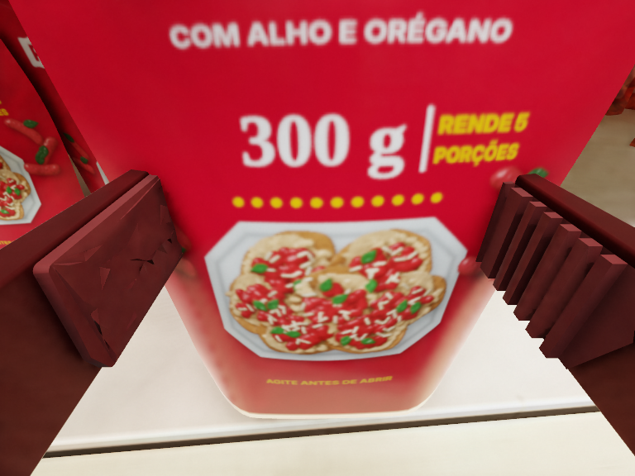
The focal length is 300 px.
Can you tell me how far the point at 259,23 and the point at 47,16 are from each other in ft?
0.115

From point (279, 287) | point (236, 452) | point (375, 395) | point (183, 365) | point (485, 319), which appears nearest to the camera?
point (279, 287)

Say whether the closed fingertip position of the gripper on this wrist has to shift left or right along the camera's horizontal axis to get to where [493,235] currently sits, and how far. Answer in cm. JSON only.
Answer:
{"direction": "right", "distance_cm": 3.5}

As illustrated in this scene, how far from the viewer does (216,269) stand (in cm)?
7.2

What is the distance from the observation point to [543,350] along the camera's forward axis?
5.0 centimetres

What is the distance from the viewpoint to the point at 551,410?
5.86 inches

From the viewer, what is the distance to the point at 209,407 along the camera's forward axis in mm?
139

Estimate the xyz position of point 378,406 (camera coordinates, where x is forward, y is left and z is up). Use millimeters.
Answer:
(102, -21, -58)

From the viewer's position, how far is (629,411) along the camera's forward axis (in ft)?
0.128

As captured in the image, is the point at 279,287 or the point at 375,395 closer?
the point at 279,287

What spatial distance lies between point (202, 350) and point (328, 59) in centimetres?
9.4

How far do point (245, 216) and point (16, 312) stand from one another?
0.037m

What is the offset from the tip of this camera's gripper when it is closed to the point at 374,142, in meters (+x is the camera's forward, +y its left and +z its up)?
(-0.024, -0.008, 0.006)

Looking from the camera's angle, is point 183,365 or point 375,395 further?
point 183,365

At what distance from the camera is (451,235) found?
6.6 centimetres

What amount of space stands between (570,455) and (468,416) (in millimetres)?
39

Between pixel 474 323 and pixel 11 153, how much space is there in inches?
9.35

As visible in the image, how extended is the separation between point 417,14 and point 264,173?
3.6 cm

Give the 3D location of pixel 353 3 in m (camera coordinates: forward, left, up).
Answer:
(0.044, -0.005, 0.035)

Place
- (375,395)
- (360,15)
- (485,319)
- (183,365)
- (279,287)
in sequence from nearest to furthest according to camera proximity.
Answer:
(360,15) < (279,287) < (375,395) < (183,365) < (485,319)

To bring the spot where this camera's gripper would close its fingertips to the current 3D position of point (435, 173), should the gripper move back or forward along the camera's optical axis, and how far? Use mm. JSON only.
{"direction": "back", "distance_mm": 20}

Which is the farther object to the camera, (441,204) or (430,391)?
(430,391)

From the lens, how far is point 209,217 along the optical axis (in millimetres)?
65

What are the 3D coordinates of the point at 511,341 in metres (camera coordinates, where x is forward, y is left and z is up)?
(0.171, -0.112, -0.060)

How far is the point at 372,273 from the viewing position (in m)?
0.069

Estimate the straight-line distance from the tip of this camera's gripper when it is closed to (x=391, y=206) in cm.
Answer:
2.2

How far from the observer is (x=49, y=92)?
0.153 m
